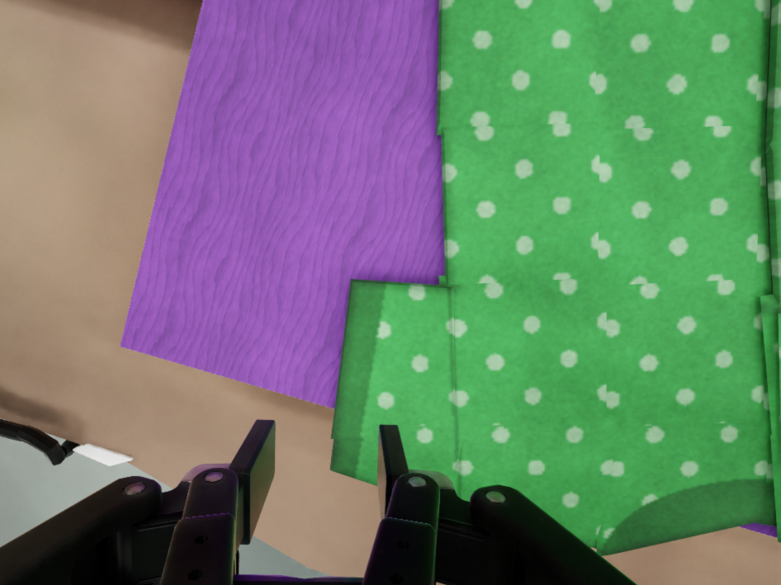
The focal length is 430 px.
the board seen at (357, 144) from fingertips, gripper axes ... 0.5 inches right / 4.8 inches up / 2.5 inches forward
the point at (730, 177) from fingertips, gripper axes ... 7.3 inches right / 4.2 inches up / 2.1 inches forward
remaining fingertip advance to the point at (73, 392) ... 6.1 inches
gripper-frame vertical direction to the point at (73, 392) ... down
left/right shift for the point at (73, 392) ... 7.7 inches left
